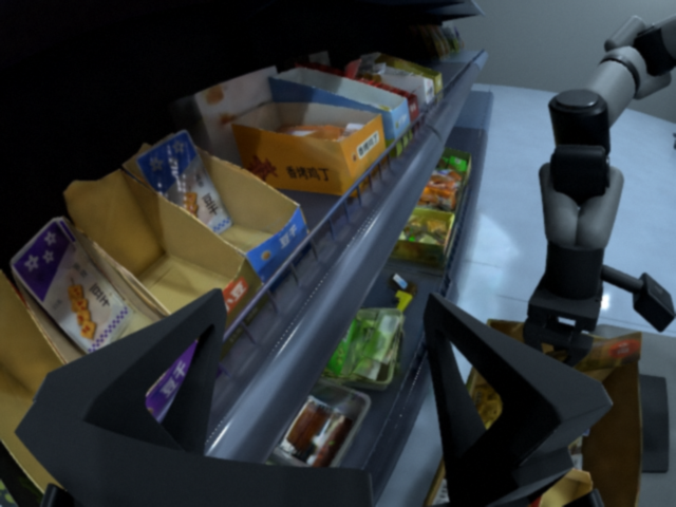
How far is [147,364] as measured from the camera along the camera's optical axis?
60 mm

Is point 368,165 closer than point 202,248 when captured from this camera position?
No

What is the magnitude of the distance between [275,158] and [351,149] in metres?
0.104

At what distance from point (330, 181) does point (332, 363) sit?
0.301m

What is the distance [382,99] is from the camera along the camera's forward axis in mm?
444

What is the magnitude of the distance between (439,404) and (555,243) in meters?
0.198

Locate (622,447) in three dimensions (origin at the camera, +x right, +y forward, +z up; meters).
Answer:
(0.346, 0.198, -0.236)

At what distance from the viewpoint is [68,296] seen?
0.197 meters

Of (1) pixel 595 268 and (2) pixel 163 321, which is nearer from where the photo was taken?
(2) pixel 163 321

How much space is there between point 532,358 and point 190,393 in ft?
0.347

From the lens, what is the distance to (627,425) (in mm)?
209

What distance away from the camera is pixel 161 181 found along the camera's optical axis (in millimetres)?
272

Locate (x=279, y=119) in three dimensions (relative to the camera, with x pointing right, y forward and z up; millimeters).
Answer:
(-94, 450, 214)

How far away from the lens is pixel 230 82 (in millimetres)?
364

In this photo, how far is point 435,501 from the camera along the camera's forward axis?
0.308 meters

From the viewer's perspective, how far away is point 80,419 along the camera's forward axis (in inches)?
1.39

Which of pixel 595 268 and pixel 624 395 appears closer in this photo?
pixel 595 268
